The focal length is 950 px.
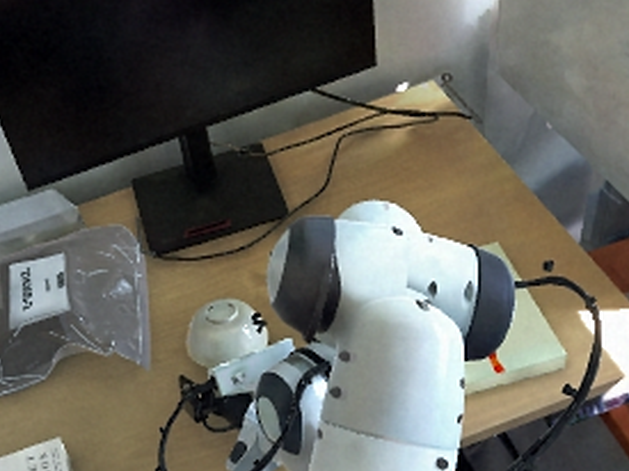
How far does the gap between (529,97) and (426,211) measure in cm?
35.2

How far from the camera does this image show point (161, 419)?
1434mm

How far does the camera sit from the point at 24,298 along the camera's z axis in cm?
148.5

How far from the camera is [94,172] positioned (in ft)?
5.871

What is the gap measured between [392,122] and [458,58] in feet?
0.766

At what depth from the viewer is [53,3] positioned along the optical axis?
4.223 ft

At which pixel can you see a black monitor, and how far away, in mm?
(257,17), 1448 mm

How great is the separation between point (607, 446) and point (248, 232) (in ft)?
2.382

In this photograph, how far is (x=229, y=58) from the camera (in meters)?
1.476

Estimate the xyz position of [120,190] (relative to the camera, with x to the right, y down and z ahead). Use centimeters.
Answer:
(-37.3, -8.6, 178.5)

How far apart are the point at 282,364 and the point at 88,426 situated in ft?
1.340

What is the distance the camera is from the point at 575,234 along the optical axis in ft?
8.372

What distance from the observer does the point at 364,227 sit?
843mm

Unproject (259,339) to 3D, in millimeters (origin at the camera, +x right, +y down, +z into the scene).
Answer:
(-87, 161, 1469)

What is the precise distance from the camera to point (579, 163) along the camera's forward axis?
2357 mm
